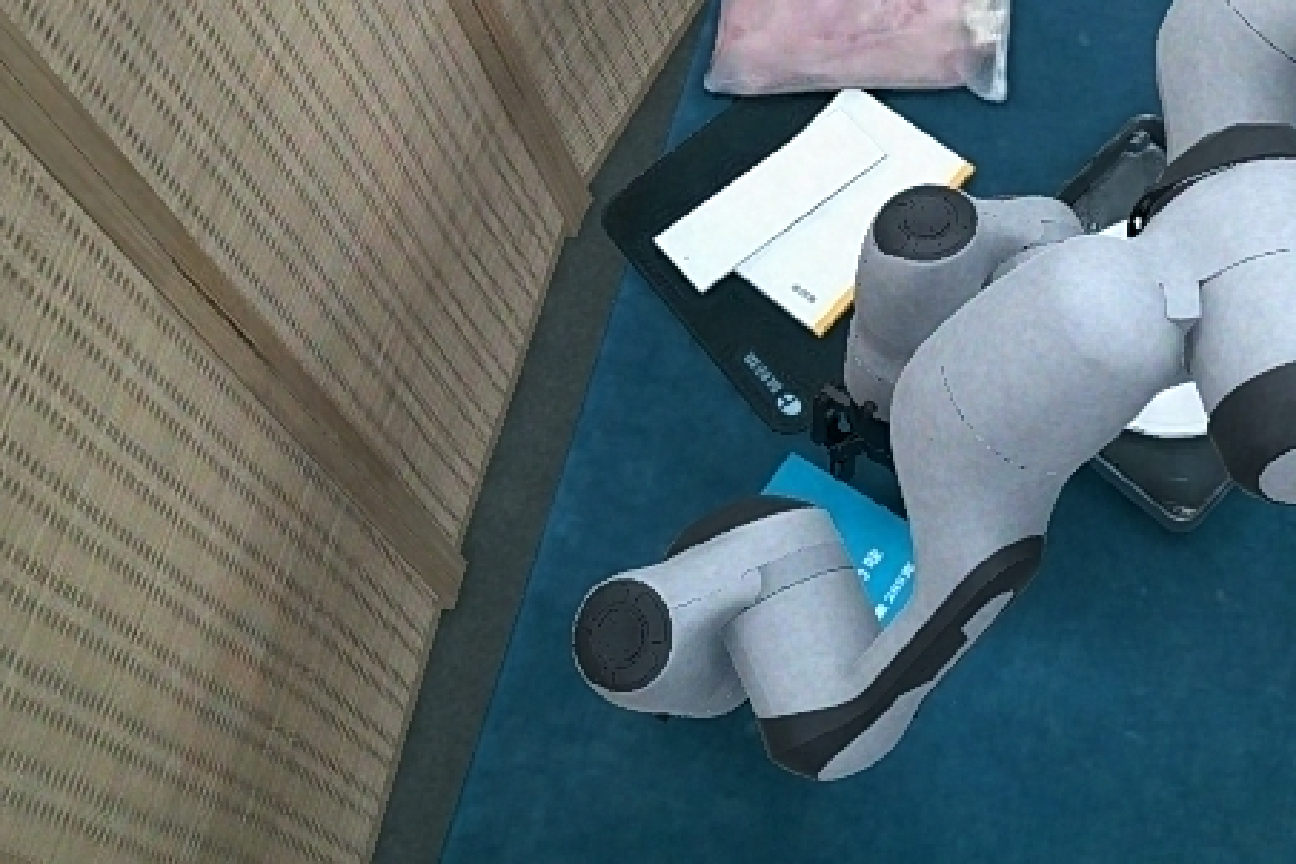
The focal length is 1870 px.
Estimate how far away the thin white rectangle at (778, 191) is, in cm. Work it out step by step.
Actual size ~ 21.0 cm
Edge pixels: (677, 266), (863, 129)
Size in pixels = sqrt((863 - 677)**2 + (266 - 129)**2) = 231 px
Depth = focal length * actual size / size in pixels = 1870 * 21.0 / 231 = 170.0 cm
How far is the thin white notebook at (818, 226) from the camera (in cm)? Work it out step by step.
Actual size ~ 21.1 cm
Edge pixels: (759, 291), (912, 125)
Size in pixels = sqrt((912 - 759)**2 + (291 - 125)**2) = 226 px
Depth = focal length * actual size / size in pixels = 1870 * 21.1 / 226 = 174.6 cm
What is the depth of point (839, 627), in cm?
115.7
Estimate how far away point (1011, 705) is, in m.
1.47
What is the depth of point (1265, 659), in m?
1.47
